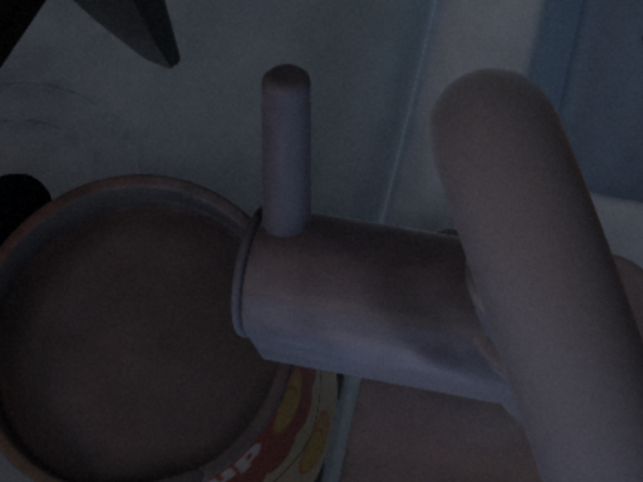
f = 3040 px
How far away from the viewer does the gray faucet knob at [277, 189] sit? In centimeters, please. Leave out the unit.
52.5
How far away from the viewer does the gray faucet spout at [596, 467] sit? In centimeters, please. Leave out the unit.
40.3
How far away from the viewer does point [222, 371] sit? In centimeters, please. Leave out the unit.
58.8
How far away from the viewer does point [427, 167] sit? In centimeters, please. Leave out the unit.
58.7
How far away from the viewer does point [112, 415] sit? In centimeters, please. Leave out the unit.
58.9
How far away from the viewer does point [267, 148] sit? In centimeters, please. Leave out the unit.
52.0
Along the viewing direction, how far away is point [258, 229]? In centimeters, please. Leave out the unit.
53.3
